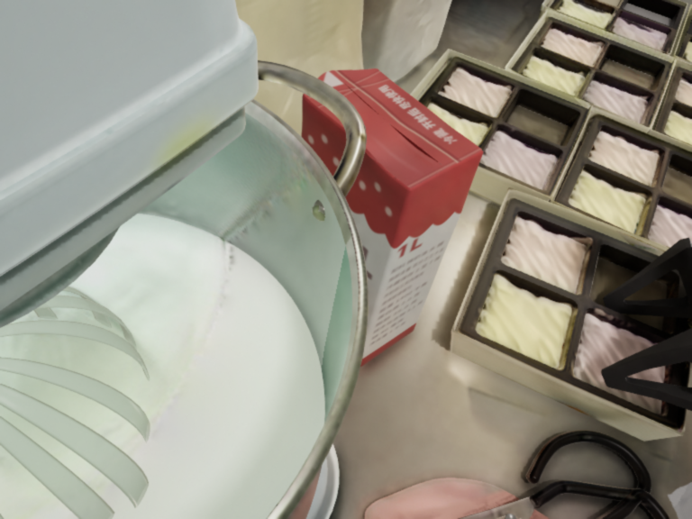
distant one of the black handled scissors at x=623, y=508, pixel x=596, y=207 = pixel x=596, y=207
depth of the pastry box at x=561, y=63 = 701 millimetres
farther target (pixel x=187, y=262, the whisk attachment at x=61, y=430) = pixel x=187, y=262
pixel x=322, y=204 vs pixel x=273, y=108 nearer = pixel x=322, y=204
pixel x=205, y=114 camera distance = 129 millimetres
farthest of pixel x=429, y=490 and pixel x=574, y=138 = pixel x=574, y=138
